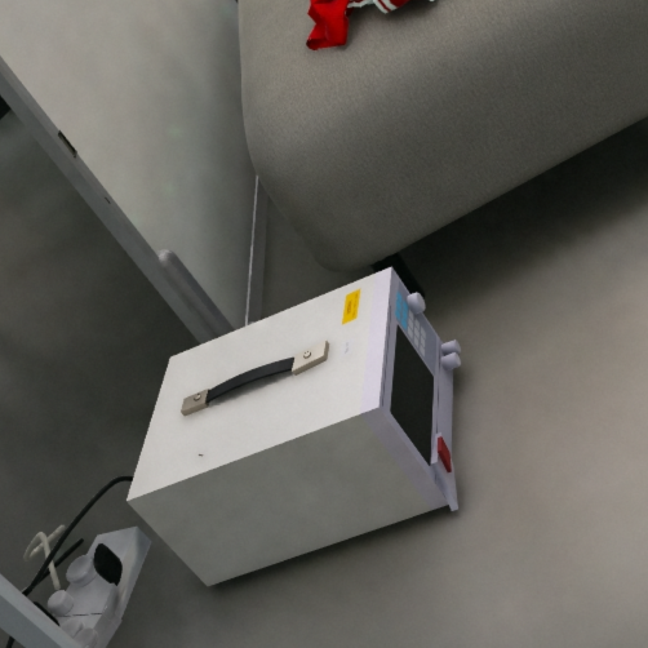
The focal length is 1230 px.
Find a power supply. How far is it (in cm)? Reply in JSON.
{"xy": [368, 407], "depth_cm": 127.3}
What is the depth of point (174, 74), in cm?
200.8
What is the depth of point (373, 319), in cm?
139.3
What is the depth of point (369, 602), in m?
1.312
